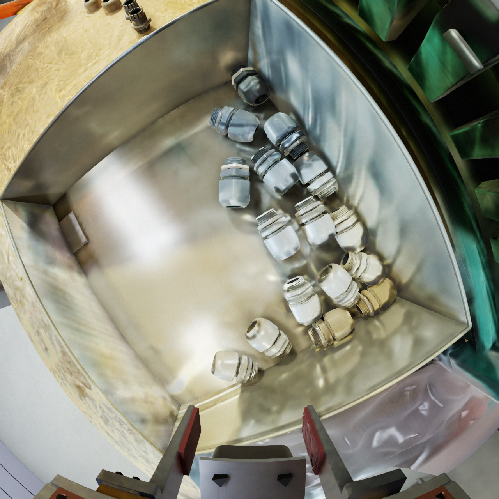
EE-frame delta to the gland at pixel (278,343):
2.7 cm right, 2.1 cm up, 9.4 cm forward
EE-frame delta to pixel (330,193):
7.6 cm right, 16.5 cm up, 8.8 cm forward
EE-frame delta to pixel (45,311):
17.7 cm left, 5.6 cm up, 2.6 cm forward
